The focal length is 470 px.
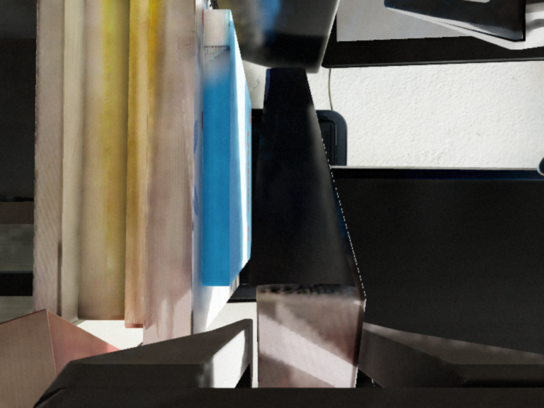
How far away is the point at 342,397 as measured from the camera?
0.053 m

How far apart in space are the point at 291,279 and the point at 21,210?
24.9 cm

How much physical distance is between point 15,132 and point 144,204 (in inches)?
17.48

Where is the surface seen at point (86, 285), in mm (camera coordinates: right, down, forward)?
(-95, 42, 239)

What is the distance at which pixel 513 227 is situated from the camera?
0.386 meters

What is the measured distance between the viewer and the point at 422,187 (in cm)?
37.9

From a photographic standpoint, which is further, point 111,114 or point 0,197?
point 0,197

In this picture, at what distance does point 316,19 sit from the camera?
352mm

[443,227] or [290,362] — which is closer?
[290,362]

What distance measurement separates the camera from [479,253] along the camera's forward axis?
15.39 inches

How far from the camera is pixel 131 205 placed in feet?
0.768

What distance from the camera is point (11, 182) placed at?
1.911ft

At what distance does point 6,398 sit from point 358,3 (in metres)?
0.475

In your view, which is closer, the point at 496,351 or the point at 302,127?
the point at 496,351

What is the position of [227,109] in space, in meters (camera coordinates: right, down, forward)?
(-0.025, -0.053, 0.260)

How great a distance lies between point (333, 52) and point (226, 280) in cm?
33.1

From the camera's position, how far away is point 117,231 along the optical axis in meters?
0.240

